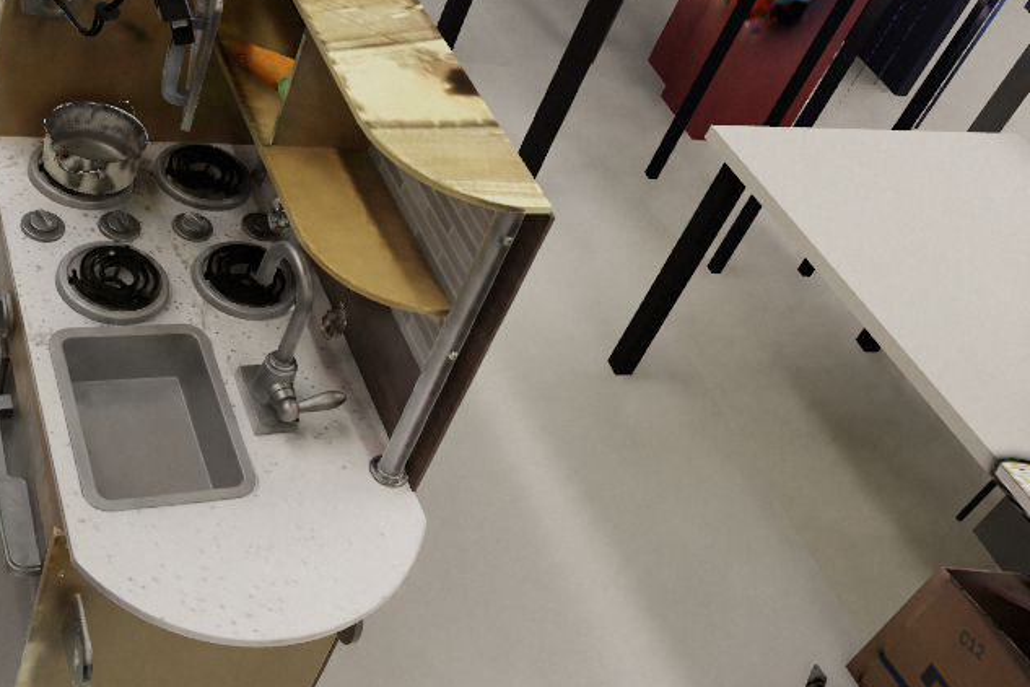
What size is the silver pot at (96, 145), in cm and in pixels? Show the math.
Physical size ≈ 12.9 cm
Opposite edges: (43, 146), (146, 146)
Apparent size = 146 - 43 = 103 px
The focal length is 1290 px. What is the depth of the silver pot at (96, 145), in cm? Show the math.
Depth = focal length × physical size / apparent size = 1290 × 12.9 / 103 = 161.6 cm
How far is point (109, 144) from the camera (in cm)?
171.1
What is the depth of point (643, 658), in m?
2.094
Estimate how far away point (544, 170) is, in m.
3.141
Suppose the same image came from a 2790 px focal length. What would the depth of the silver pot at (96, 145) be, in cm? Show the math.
Depth = focal length × physical size / apparent size = 2790 × 12.9 / 103 = 349.4 cm
